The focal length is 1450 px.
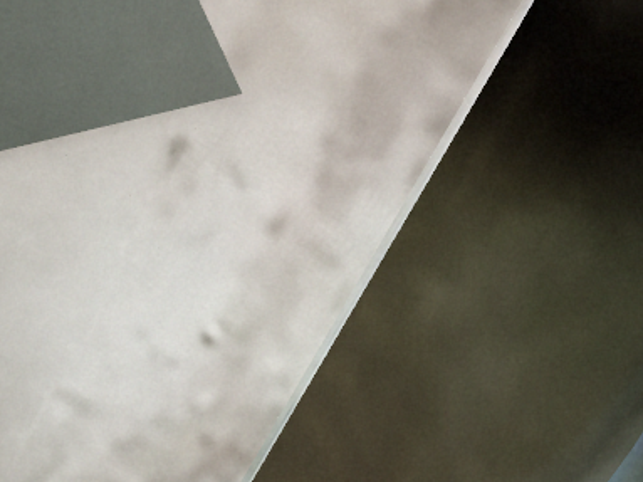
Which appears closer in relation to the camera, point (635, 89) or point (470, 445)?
point (635, 89)

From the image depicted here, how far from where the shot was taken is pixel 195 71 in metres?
0.21

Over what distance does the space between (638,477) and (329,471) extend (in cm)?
10.1

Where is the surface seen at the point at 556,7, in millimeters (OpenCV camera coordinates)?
(70, -69, 429)

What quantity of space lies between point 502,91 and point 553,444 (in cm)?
12.0

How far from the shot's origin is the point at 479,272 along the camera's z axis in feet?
1.50

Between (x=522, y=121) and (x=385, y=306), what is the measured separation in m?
0.07

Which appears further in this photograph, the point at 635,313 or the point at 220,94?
the point at 635,313

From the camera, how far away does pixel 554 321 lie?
0.46 meters

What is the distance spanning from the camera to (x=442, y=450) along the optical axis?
0.48 meters

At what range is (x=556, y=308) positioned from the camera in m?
0.46

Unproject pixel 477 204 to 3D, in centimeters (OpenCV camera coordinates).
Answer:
(4.8, -1.1, 45.0)

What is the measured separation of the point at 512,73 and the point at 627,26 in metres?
0.04

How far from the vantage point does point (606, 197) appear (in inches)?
17.58

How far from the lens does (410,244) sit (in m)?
0.46

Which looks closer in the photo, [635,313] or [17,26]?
[17,26]

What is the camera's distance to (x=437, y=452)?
1.565 ft

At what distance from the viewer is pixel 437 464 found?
478 mm

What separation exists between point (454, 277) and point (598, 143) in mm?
62

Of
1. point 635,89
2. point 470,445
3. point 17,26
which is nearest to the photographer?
point 17,26

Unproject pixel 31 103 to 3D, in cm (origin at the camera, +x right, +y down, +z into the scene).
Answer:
(-4.2, -2.0, 21.6)

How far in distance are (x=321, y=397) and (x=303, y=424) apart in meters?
0.01

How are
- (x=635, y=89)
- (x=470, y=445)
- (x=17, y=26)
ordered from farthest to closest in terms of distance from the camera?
1. (x=470, y=445)
2. (x=635, y=89)
3. (x=17, y=26)
